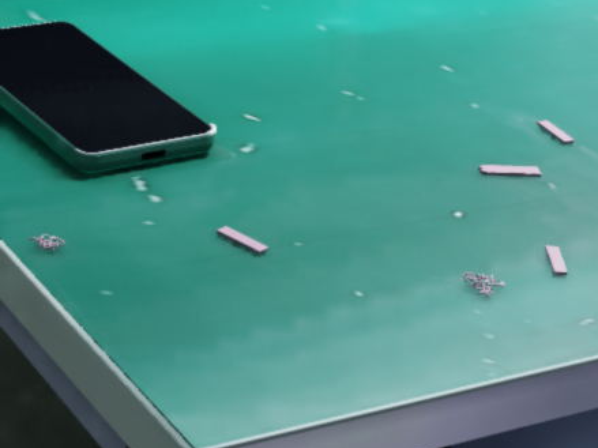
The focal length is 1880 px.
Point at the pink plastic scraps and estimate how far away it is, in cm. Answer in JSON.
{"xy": [537, 172], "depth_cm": 96.0}
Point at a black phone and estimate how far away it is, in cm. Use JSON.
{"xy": [40, 61], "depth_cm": 98.9}
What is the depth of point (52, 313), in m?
0.787
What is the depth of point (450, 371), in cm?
77.2
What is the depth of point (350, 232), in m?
0.879
